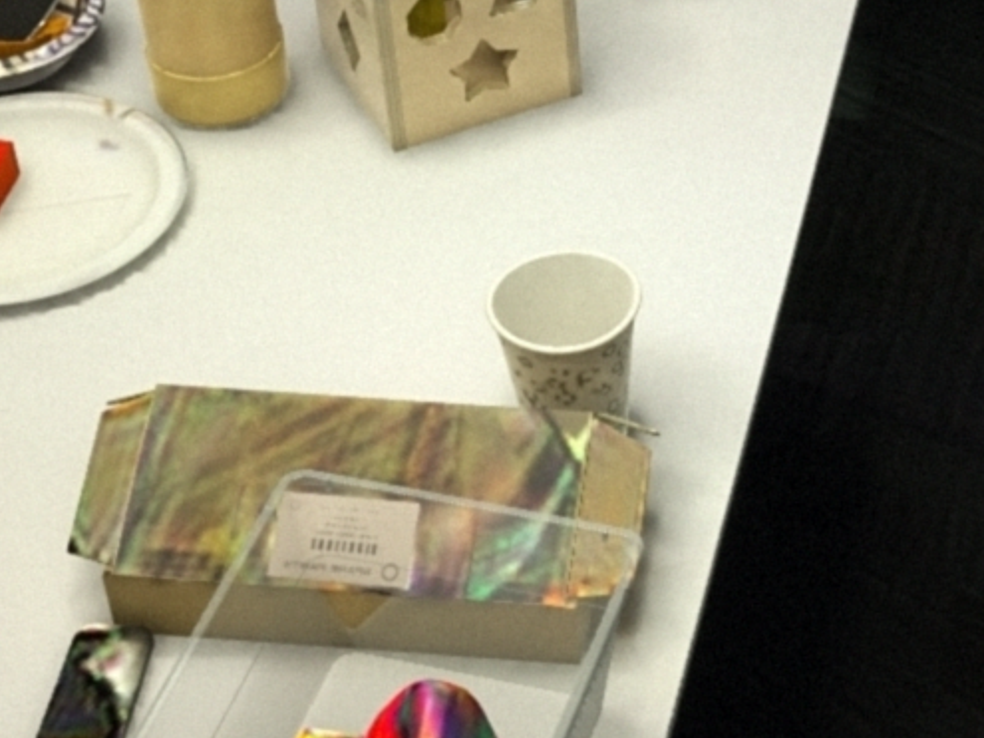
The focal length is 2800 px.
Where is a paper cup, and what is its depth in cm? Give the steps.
Location: (573, 321)
Edges: (489, 321), (631, 337)
Span in the image = sqrt((631 - 489)**2 + (337 - 321)**2) = 143 px
Actual span ~ 8.1 cm
Distance from the camera = focal length * actual span / span in the image = 2800 * 8.1 / 143 = 158.6 cm
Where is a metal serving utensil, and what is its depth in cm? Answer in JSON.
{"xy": [36, 2], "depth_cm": 196.9}
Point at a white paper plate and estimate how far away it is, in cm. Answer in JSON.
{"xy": [128, 178], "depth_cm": 185.4}
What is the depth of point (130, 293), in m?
1.77
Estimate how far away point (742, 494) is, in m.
2.67
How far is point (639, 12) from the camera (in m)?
1.99
